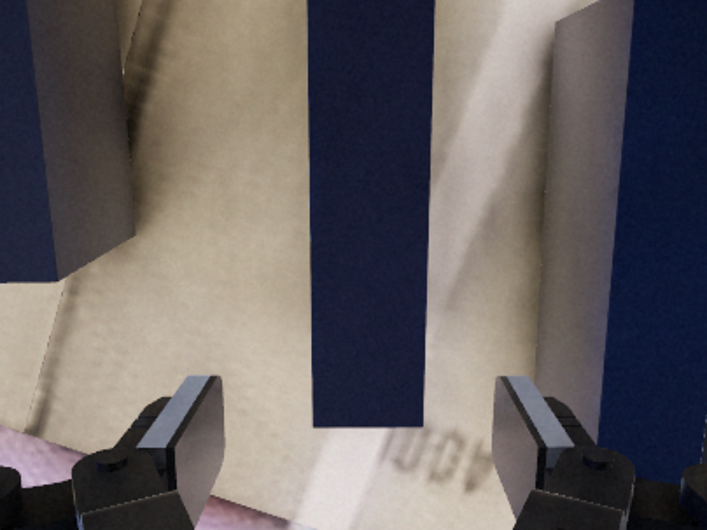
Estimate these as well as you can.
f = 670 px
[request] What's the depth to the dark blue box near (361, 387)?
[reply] 202 mm.
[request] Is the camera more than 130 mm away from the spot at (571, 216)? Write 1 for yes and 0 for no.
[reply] 1
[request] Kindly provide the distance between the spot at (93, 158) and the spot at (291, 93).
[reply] 77 mm.
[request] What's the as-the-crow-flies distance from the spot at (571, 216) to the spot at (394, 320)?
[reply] 80 mm.
